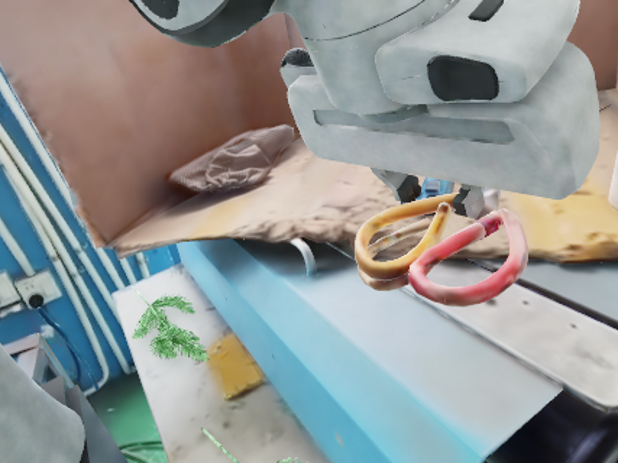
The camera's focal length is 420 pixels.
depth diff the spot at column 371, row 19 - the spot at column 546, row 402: -6 cm.
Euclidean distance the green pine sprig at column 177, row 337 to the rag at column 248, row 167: 24 cm.
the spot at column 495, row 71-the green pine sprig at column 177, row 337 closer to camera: The spot at column 495, row 71.
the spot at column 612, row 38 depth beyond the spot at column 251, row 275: 19 cm.
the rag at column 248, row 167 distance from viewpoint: 58 cm.
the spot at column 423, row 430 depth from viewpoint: 26 cm.
